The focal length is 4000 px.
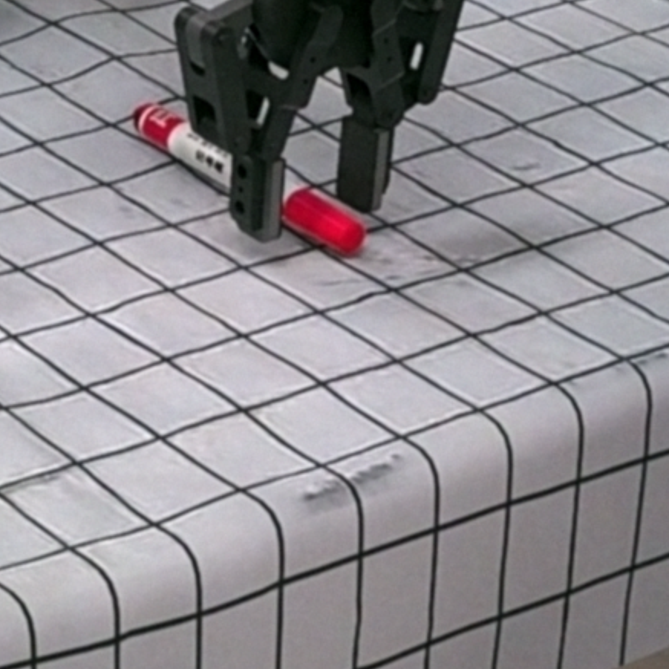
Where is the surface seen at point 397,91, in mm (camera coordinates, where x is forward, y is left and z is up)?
(1627, -26, 99)

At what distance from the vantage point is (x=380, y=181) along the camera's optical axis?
5.391 ft

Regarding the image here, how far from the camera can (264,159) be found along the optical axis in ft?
5.249

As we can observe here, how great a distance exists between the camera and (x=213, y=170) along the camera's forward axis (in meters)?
1.682

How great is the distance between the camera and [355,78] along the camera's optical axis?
5.370ft

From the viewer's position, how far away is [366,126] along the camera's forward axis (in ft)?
5.370

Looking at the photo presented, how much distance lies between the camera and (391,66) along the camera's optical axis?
1.612 m

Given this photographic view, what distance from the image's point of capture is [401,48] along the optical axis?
1.647 m

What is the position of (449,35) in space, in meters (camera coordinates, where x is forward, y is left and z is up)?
(1.634, -0.047, 0.122)

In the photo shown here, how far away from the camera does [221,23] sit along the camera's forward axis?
1.552 m

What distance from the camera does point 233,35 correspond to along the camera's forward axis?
5.101 ft

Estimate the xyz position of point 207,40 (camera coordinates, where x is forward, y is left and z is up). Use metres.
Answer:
(1.550, 0.049, 0.114)

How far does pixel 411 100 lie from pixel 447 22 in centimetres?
3.6
